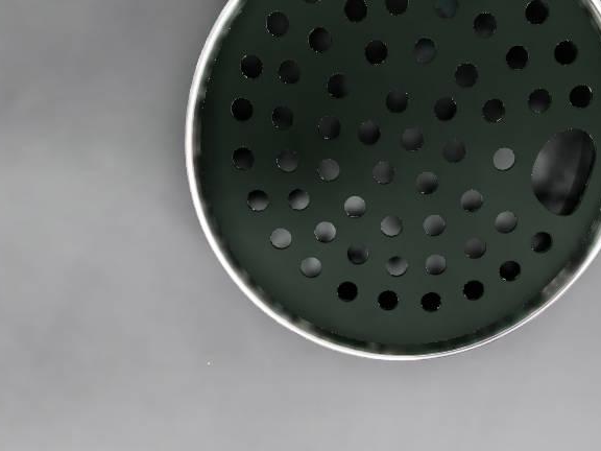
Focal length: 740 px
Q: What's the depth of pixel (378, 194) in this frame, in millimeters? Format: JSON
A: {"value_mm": 150}
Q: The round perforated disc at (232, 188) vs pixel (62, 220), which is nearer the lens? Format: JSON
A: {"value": "round perforated disc at (232, 188)"}
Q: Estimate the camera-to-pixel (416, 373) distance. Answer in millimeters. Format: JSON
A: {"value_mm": 195}
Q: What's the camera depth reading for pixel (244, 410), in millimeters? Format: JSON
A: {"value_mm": 201}
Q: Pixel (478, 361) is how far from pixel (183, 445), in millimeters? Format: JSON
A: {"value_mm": 83}
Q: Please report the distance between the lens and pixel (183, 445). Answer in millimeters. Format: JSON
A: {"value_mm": 204}
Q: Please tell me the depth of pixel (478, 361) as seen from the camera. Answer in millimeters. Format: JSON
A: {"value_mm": 193}
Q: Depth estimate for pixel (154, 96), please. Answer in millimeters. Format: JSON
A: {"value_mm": 182}
